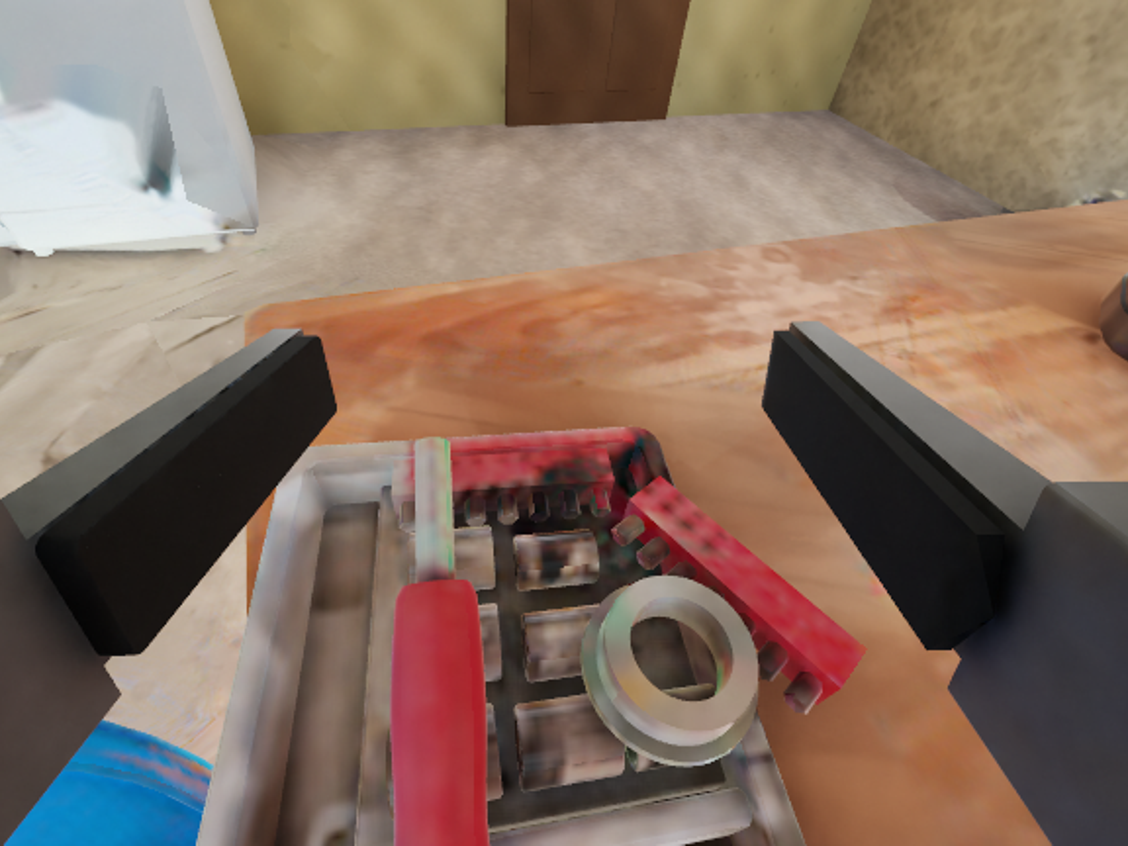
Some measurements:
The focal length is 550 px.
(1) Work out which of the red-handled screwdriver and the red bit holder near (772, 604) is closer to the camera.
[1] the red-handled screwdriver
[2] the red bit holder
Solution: 1
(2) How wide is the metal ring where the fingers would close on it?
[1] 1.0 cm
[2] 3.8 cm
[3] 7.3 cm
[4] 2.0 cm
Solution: 2
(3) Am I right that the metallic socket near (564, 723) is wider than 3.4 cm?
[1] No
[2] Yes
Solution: 1
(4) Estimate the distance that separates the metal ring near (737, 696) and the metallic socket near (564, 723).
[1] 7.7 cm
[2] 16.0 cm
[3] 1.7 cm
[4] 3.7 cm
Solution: 4
